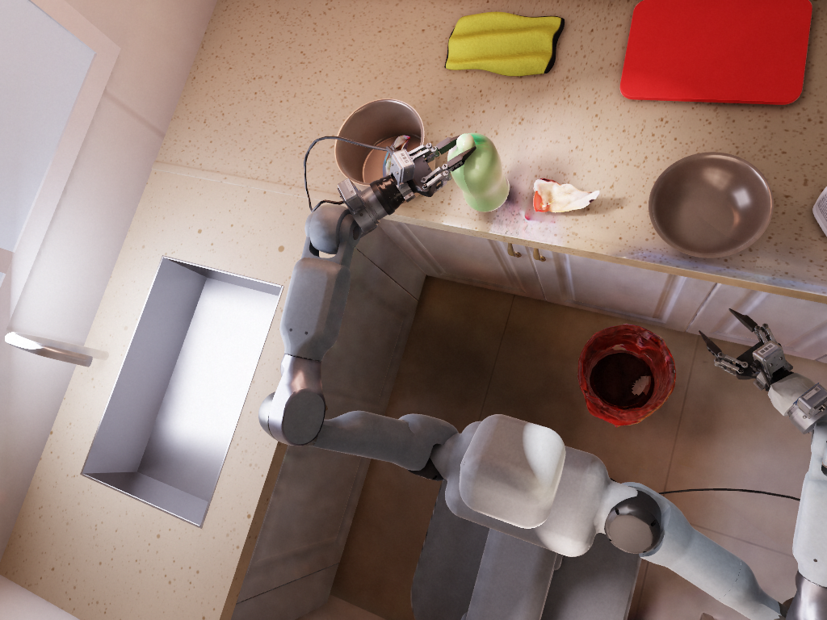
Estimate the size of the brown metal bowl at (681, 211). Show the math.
Actual size ≈ 20.9 cm
Edges: (711, 151), (711, 258)
Apparent size = 258 − 151 = 107 px
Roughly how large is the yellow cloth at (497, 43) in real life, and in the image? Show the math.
Actual size ≈ 25.2 cm
Edges: (449, 39), (556, 48)
Apparent size = √((556 − 449)² + (48 − 39)²) = 107 px
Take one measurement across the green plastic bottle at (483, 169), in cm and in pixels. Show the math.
Actual size ≈ 9.6 cm
Edges: (456, 183), (501, 160)
Apparent size = √((501 − 456)² + (183 − 160)²) = 51 px
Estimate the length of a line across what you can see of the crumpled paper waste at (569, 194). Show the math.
Actual size ≈ 13.5 cm
Edges: (534, 194), (598, 194)
Apparent size = 598 − 534 = 64 px
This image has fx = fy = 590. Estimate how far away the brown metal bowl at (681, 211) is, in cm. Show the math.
Distance = focal length × actual size / apparent size = 590 × 20.9 / 107 = 115.2 cm
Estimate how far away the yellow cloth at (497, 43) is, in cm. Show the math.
Distance = focal length × actual size / apparent size = 590 × 25.2 / 107 = 139.0 cm
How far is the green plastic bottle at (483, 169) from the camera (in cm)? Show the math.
Distance = focal length × actual size / apparent size = 590 × 9.6 / 51 = 111.1 cm
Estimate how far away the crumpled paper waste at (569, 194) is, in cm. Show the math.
Distance = focal length × actual size / apparent size = 590 × 13.5 / 64 = 124.5 cm
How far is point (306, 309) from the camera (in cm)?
107.2
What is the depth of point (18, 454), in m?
1.447
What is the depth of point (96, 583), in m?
1.375
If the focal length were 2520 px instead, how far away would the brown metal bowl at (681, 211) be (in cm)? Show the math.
Distance = focal length × actual size / apparent size = 2520 × 20.9 / 107 = 492.2 cm
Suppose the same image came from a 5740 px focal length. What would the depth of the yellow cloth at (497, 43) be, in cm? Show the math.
Distance = focal length × actual size / apparent size = 5740 × 25.2 / 107 = 1351.9 cm
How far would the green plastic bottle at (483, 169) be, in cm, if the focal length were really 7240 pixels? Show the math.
Distance = focal length × actual size / apparent size = 7240 × 9.6 / 51 = 1362.8 cm
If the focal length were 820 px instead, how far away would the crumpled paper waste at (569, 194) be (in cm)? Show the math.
Distance = focal length × actual size / apparent size = 820 × 13.5 / 64 = 173.0 cm
